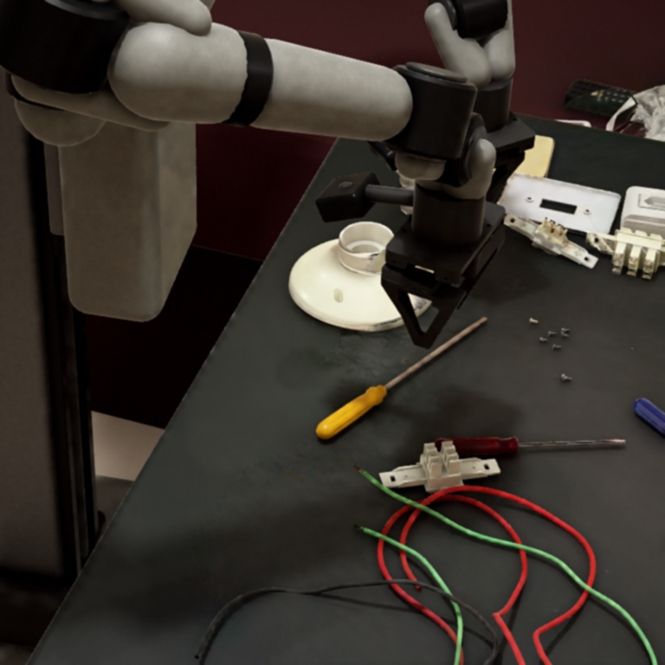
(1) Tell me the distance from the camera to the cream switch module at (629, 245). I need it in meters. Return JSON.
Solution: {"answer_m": 1.80}
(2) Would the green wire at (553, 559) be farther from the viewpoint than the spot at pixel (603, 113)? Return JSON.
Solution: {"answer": false}
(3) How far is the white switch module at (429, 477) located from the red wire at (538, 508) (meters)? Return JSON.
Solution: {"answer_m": 0.10}
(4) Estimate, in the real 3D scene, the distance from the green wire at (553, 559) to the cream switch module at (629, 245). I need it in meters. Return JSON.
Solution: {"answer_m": 0.43}
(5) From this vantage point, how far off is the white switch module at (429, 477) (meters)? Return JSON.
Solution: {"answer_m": 1.55}
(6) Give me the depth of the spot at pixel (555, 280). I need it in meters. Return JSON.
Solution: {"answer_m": 1.80}
